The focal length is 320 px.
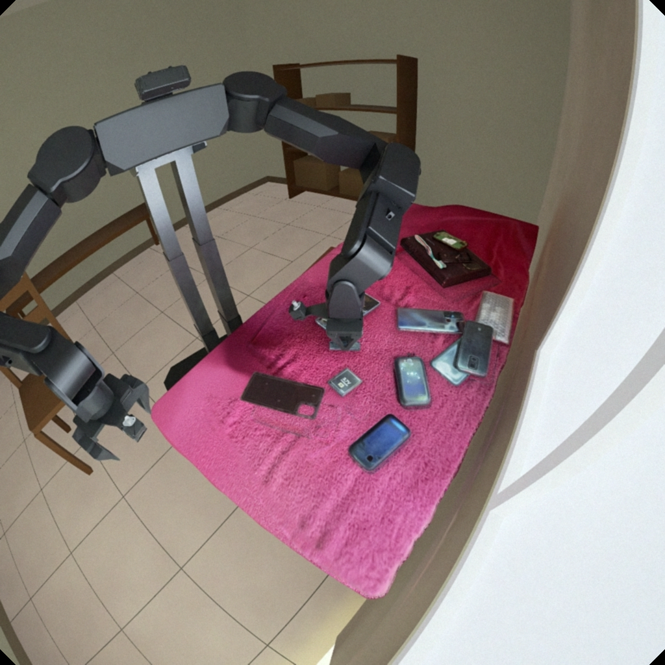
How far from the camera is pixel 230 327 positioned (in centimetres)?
99.5

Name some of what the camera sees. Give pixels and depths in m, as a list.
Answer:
- glossy grey phone (406, 320): 0.724 m
- dark phone back cover (267, 395): 0.610 m

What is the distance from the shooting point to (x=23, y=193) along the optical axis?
1.085 ft

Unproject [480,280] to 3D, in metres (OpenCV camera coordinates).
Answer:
(0.425, -0.148, 0.832)

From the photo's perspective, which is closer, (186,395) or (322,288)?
(186,395)

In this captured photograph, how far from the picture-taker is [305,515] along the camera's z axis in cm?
44.8

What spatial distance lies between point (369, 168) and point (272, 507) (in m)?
0.67

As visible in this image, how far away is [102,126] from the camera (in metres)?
0.37

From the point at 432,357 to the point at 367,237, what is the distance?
31.4 cm

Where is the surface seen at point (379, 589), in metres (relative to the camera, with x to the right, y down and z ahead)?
(0.070, 0.379, 0.356)

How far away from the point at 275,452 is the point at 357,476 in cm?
14.9

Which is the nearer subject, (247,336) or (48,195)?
(48,195)

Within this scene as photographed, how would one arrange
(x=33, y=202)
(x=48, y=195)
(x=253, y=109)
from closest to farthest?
(x=33, y=202)
(x=48, y=195)
(x=253, y=109)

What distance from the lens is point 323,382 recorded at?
63.0 cm

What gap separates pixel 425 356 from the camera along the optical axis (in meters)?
0.66

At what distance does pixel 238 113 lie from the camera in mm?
531

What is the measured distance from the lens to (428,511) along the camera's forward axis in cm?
43.7

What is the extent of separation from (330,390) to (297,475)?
182 millimetres
